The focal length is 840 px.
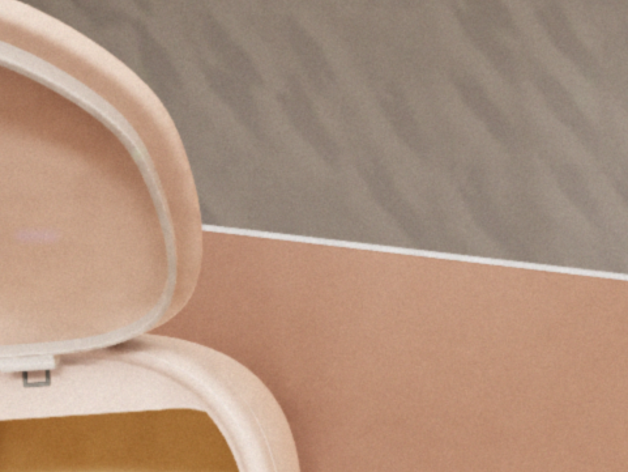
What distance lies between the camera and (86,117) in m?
0.114

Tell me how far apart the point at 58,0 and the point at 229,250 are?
839mm

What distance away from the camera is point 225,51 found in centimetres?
104.2

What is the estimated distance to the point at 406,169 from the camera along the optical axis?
3.350ft

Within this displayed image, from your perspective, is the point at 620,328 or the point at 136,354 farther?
the point at 620,328

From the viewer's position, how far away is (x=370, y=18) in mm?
1045

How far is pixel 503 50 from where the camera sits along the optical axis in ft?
3.407

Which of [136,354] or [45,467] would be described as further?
[45,467]

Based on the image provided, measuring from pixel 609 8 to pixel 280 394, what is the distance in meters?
0.889

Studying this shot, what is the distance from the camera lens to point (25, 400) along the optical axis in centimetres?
18.9

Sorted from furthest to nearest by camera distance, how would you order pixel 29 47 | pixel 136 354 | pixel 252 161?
pixel 252 161, pixel 136 354, pixel 29 47

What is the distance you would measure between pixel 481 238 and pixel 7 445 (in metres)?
0.774

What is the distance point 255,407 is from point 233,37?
35.03 inches

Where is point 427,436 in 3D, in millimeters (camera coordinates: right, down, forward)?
(42, 75, 311)

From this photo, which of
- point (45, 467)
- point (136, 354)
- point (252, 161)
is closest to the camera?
point (136, 354)

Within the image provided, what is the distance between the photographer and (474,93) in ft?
3.386

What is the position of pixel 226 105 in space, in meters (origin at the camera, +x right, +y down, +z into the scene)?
(-0.107, -0.160, 1.033)

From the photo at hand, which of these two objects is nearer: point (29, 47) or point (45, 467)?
point (29, 47)

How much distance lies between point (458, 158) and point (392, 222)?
11.3 centimetres

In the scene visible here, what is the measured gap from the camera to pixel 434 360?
0.314m

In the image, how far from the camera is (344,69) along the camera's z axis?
103.7 cm

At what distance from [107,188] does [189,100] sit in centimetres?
92.7

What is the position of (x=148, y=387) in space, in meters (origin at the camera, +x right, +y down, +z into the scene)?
(-0.038, 0.034, 0.189)
